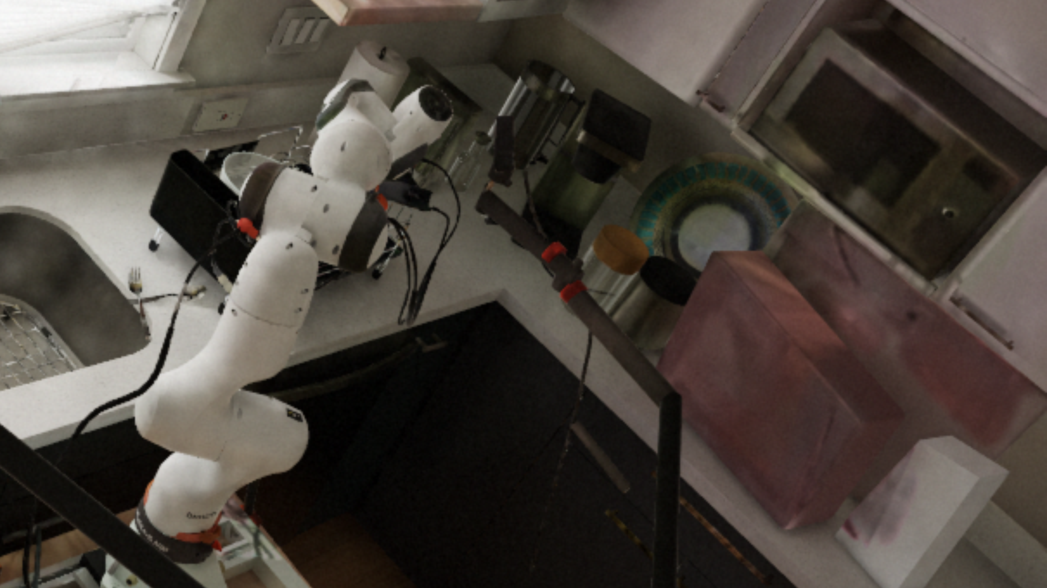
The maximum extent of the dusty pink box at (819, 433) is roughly 0.52 m.
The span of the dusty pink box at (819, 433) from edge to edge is 0.35 m.
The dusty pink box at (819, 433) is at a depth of 2.74 m.
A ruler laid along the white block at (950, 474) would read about 0.33 m.
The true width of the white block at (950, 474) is 0.20 m.
